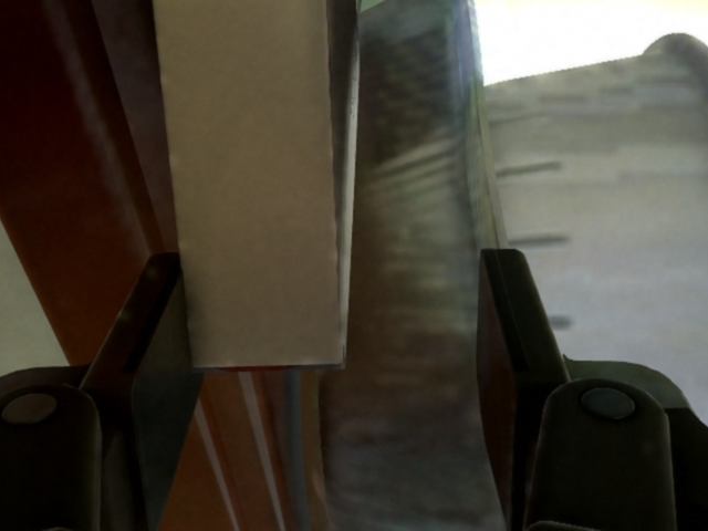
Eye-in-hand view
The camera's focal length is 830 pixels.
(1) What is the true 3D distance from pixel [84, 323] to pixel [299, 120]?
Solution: Approximately 9.7 centimeters
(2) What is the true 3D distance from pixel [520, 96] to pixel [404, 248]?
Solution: Approximately 9.5 centimeters
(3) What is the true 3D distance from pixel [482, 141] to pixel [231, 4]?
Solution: Approximately 17.3 centimeters
